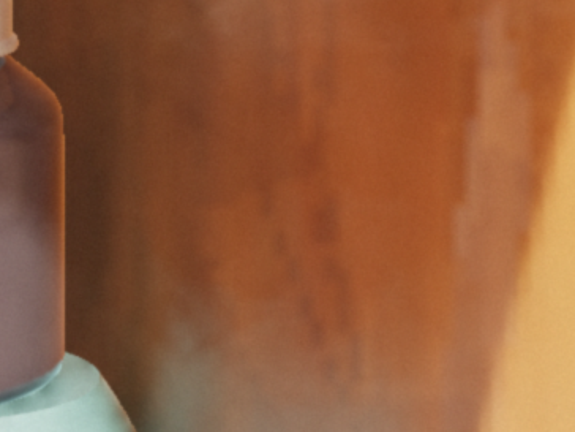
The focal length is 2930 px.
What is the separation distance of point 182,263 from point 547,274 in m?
0.18

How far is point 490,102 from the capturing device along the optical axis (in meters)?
0.46

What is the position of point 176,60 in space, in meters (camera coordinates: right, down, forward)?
(-0.023, -0.032, 0.610)

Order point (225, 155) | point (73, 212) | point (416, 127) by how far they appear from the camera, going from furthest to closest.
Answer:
point (73, 212) > point (225, 155) > point (416, 127)

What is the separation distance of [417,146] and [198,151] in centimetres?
11.6

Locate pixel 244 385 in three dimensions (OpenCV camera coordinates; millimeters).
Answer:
(-9, 34, 581)

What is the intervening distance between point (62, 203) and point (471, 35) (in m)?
0.16

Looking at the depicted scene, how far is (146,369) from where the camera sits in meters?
0.64

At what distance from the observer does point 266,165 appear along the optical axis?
56.2 cm

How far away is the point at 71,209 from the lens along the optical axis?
691 millimetres

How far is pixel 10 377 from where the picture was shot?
0.59 metres

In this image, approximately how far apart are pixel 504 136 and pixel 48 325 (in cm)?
17.1

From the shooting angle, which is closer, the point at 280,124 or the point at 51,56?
the point at 280,124

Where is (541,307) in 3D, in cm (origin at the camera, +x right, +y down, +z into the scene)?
(3.9, 1.4, 44.9)

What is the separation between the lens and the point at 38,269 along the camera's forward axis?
1.961 feet

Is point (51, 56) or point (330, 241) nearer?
point (330, 241)

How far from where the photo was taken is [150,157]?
63.0 centimetres

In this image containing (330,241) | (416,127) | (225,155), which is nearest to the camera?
(416,127)

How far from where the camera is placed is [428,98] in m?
0.48

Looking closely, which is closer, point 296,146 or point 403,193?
point 403,193

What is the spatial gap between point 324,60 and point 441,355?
0.07m

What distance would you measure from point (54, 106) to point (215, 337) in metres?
0.06

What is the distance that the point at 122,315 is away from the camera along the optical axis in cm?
65.7
